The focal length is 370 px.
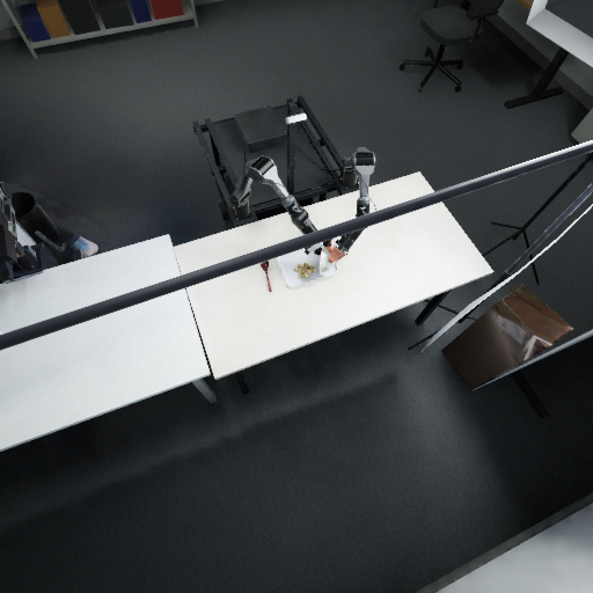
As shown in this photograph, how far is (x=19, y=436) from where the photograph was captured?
1.402 metres

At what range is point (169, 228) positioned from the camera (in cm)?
277.6

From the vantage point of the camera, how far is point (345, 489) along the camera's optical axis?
2032mm

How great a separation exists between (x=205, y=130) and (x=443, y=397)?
216.1 centimetres

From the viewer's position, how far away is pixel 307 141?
7.190 feet

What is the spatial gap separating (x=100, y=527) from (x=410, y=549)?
1.597m

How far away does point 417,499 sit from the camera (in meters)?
2.019

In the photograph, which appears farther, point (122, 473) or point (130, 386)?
point (122, 473)

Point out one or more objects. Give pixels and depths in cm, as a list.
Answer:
- carton (522, 329): 170.6 cm
- box (264, 130): 212.4 cm

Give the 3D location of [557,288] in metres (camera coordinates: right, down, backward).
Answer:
(1.845, -0.053, -2.640)

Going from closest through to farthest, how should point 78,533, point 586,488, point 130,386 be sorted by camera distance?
1. point 130,386
2. point 78,533
3. point 586,488

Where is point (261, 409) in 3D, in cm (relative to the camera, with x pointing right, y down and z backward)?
(-20.9, 66.7, -220.8)

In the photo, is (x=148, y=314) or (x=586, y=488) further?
(x=586, y=488)

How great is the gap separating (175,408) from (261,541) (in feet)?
2.781

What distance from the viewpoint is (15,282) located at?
1.710 m

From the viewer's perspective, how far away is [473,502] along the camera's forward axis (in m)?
2.022

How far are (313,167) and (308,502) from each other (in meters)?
1.829

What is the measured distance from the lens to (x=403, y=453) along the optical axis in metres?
2.122
